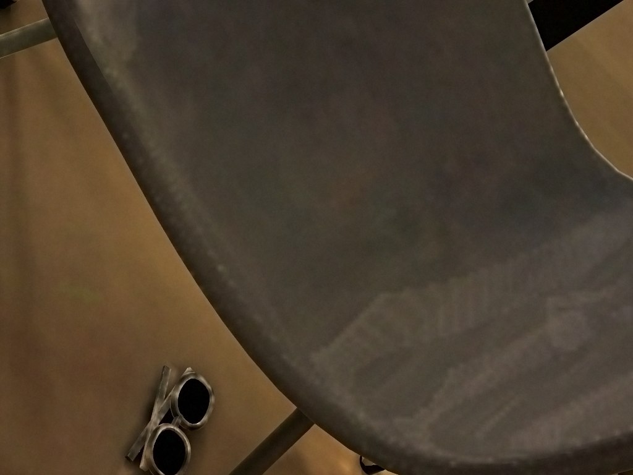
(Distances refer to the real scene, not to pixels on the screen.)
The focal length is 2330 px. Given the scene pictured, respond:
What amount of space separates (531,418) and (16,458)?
54.3 centimetres

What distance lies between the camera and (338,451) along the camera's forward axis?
6.852 feet

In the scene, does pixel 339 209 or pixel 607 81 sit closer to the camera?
pixel 339 209

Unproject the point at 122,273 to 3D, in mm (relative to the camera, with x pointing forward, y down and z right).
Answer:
(1974, 30, -165)

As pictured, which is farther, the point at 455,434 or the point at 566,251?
the point at 566,251

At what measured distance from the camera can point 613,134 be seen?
2620mm

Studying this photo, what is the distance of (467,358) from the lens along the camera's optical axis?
4.911 ft

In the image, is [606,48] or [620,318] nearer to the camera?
[620,318]

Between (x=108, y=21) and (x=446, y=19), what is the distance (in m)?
0.349

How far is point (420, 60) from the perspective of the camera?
1.611m

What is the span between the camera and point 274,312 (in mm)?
1399

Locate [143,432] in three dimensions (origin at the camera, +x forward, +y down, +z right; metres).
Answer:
(1.912, 0.160, -0.142)

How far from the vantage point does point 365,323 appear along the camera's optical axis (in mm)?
1469

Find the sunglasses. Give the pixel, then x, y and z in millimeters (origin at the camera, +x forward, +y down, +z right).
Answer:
(172, 449), at (1911, 174, -118)

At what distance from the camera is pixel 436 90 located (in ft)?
5.301

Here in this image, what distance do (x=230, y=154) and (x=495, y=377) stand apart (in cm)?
22.6

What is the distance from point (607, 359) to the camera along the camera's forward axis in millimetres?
1488

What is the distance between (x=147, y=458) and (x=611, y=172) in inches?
18.06
